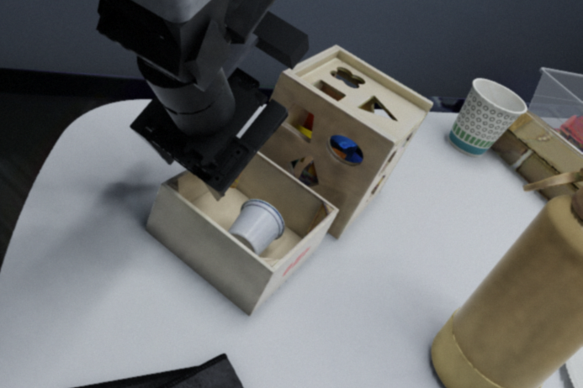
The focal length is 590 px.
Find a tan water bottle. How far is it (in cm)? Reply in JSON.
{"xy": [490, 362], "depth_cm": 50.5}
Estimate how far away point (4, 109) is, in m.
1.791
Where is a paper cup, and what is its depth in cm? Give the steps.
Position in the image: (471, 128)
Edge pixels: (472, 156), (503, 86)
Apparent span = √((503 - 472)² + (156 - 86)²) = 77 px
Actual span ≈ 12.2 cm
Depth = focal length × actual span / apparent span = 590 × 12.2 / 77 = 93.5 cm
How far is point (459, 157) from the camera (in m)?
0.923
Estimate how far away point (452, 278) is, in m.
0.677
